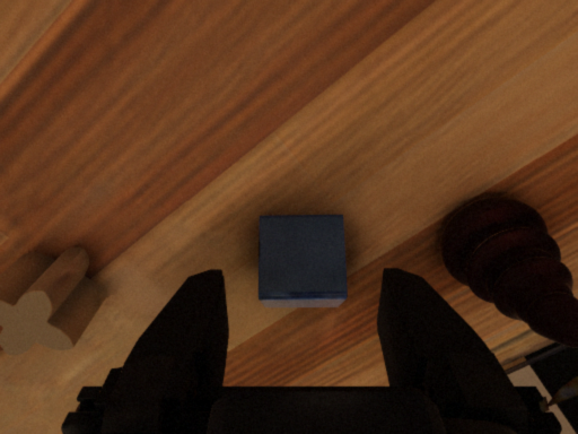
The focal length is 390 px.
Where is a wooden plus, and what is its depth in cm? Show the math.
Position in the image: (72, 298)
Opposite edges: (46, 255), (55, 350)
Span in pixels = sqrt((55 - 46)**2 + (350 - 255)**2) = 95 px
Actual span ~ 3.4 cm
Depth = focal length * actual span / span in pixels = 390 * 3.4 / 95 = 14.0 cm
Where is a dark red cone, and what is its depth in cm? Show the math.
Position in the image: (490, 231)
Opposite edges: (496, 308), (548, 232)
Span in pixels = sqrt((548 - 496)**2 + (308 - 232)**2) = 92 px
Actual span ~ 2.7 cm
Depth = focal length * actual span / span in pixels = 390 * 2.7 / 92 = 11.4 cm
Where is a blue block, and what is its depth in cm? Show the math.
Position in the image: (286, 242)
Opposite edges: (303, 214), (303, 307)
Span in pixels = 307 - 214 = 93 px
Actual span ~ 3.4 cm
Depth = focal length * actual span / span in pixels = 390 * 3.4 / 93 = 14.3 cm
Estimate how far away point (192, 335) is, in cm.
9.0
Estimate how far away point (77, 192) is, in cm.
13.2
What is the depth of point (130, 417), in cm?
7.3
